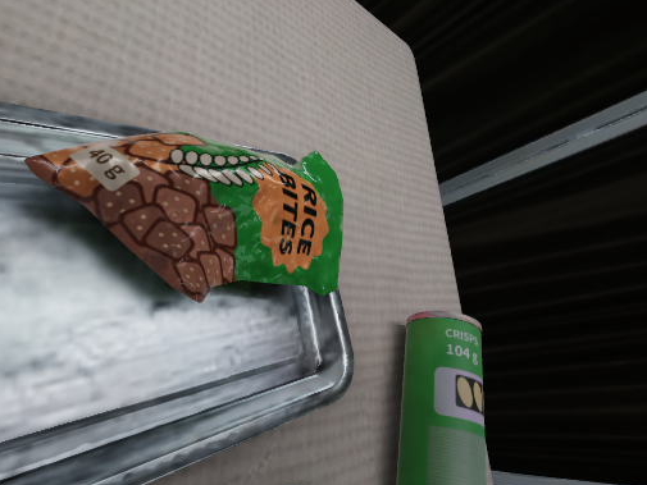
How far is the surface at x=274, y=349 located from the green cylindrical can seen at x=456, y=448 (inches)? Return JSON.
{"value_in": 5.9}
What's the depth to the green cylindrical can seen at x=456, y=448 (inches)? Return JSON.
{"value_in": 11.1}
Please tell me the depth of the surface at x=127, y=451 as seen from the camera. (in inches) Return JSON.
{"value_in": 7.5}
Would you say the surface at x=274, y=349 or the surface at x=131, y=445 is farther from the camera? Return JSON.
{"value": "surface at x=274, y=349"}
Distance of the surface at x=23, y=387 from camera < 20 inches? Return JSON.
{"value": true}
